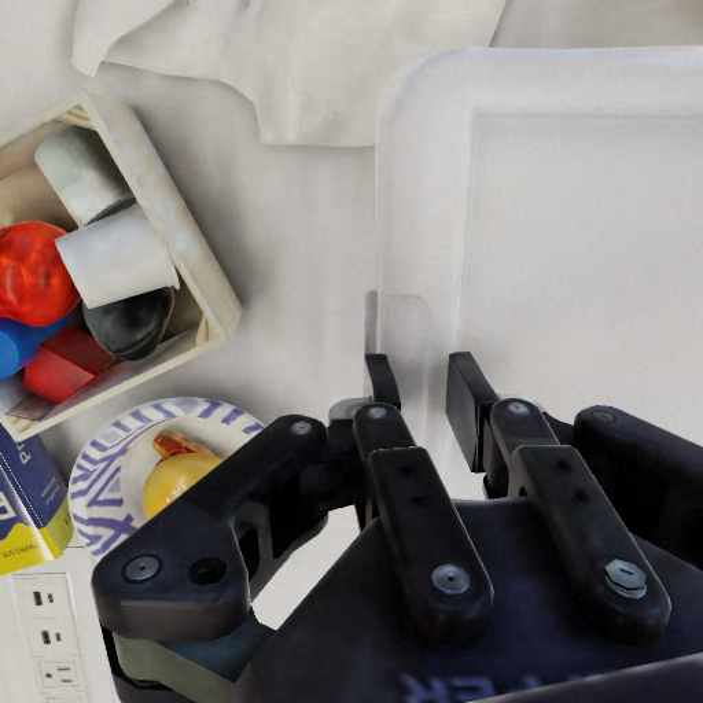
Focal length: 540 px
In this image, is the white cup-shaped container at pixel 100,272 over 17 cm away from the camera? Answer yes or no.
yes

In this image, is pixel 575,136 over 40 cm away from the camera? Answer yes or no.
no

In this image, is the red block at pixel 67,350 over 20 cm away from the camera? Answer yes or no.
yes

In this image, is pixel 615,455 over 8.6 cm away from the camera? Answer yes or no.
yes

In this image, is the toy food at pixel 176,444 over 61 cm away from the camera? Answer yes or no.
no

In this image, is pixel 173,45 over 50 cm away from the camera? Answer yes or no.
no

